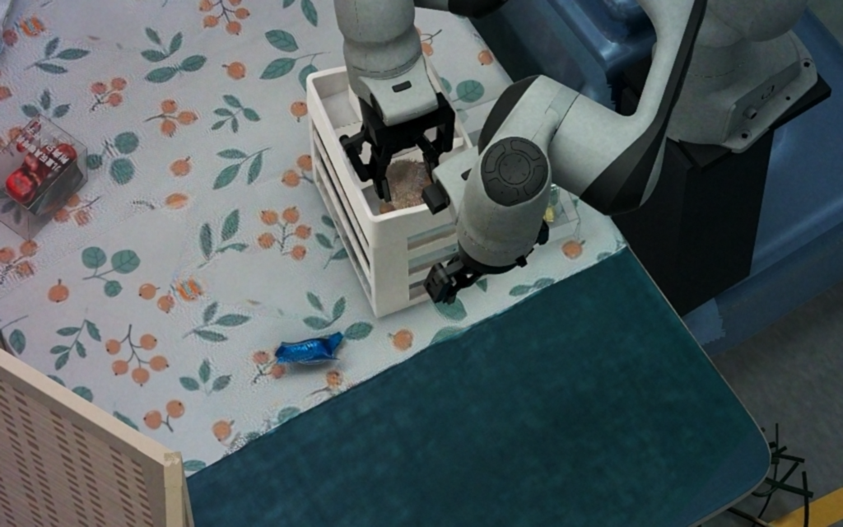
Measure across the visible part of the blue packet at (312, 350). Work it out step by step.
Physical span ≈ 7.3 cm
Opposite edges: (277, 357), (336, 346)
Span in pixels = √((336 - 277)² + (357 - 346)²) = 60 px
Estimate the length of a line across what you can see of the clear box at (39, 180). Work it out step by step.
Physical span ≈ 10.7 cm
Opposite edges: (5, 147), (64, 204)
Span in pixels = √((64 - 5)² + (204 - 147)²) = 82 px
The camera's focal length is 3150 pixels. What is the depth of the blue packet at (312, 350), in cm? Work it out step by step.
Depth = focal length · physical span / span in pixels = 3150 · 7.3 / 60 = 383.2 cm
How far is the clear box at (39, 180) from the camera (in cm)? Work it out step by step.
Depth = focal length · physical span / span in pixels = 3150 · 10.7 / 82 = 411.0 cm
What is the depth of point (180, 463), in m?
2.691
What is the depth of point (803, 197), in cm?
441.9
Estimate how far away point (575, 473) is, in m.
3.747
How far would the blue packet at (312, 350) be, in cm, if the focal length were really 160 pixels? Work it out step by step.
Depth = focal length · physical span / span in pixels = 160 · 7.3 / 60 = 19.5 cm
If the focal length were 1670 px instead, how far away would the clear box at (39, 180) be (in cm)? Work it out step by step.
Depth = focal length · physical span / span in pixels = 1670 · 10.7 / 82 = 217.9 cm
